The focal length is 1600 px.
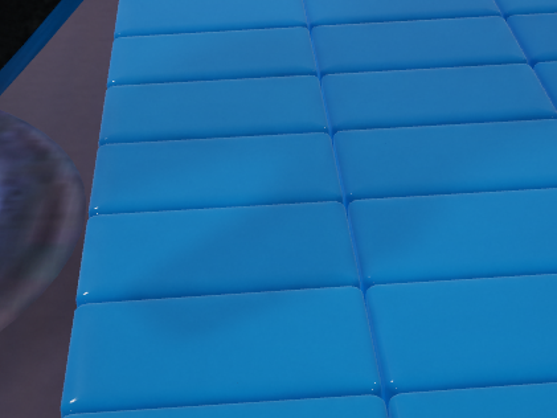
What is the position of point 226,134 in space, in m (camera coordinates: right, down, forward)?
(-0.011, -0.017, 0.354)

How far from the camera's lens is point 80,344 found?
0.887 ft

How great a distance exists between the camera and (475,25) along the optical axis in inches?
16.24

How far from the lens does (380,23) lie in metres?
0.42

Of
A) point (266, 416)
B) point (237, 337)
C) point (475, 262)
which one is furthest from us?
point (475, 262)

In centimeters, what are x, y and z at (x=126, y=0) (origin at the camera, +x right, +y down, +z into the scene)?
(-4.2, -5.8, 44.6)

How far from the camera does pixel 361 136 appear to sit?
1.140 ft

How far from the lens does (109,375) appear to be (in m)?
0.26

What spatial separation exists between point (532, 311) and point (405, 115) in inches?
3.71

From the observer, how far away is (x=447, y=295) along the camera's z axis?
279mm

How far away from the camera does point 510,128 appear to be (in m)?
0.35

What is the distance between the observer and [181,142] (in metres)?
0.35

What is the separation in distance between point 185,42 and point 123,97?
0.04 metres

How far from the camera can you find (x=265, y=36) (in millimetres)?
412

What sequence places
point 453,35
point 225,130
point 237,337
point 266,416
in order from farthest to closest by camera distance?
1. point 453,35
2. point 225,130
3. point 237,337
4. point 266,416

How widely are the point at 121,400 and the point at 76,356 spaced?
0.02 m

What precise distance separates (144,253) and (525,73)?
0.12 m

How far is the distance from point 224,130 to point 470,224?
0.238ft

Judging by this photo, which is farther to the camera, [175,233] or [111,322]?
[175,233]

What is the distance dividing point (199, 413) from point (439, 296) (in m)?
0.05

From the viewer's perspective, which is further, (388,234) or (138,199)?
(138,199)

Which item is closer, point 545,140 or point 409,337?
point 409,337

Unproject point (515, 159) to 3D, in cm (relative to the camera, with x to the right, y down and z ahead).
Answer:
(4.9, -1.0, 33.3)
